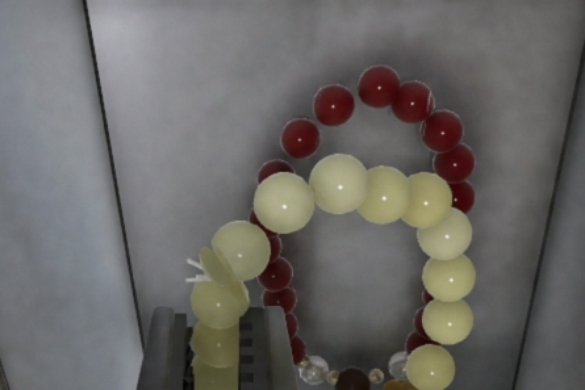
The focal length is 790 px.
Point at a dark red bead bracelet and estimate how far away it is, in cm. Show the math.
Pixel: (385, 91)
Edge pixels: (373, 65), (468, 177)
Size in pixels = sqrt((468 - 373)^2 + (177 - 65)^2) = 147 px
Physical size: about 2.9 cm
Distance = focal length * physical size / size in pixels = 790 * 2.9 / 147 = 15.6 cm
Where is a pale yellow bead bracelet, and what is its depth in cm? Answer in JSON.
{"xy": [335, 177], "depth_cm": 12.4}
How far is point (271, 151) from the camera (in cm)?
16.7
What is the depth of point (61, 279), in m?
0.147
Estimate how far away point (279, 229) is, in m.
0.124
